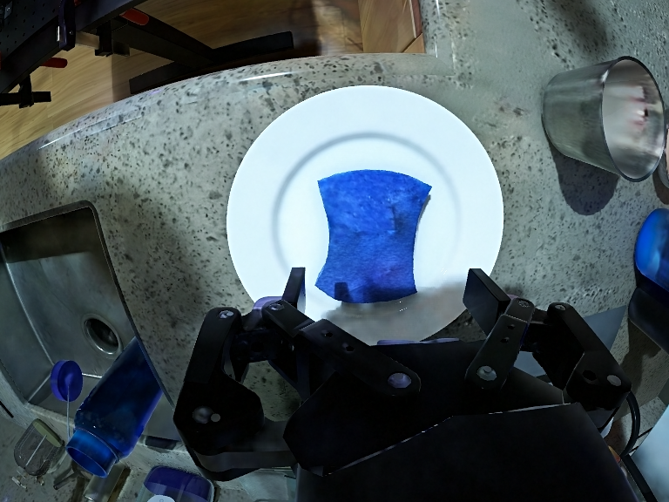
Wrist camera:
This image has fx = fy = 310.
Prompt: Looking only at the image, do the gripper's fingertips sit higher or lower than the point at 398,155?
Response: The gripper's fingertips are lower in the image.

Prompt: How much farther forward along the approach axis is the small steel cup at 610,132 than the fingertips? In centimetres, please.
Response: Something like 7 centimetres.

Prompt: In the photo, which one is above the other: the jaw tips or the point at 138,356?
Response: The jaw tips appear above the point at 138,356 in the photo.

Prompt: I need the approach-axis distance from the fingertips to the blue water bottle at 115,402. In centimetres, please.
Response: 5 centimetres.

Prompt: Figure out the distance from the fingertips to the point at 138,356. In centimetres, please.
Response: Around 41 centimetres to the point at 138,356.

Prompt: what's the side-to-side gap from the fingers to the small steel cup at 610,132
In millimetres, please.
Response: Around 228 millimetres right.

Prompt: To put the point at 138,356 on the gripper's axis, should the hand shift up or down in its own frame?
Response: You'd move down.

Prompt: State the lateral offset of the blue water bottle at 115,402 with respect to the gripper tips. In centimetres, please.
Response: Probably 31 centimetres left.

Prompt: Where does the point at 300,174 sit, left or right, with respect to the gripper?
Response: Confirmed: left.

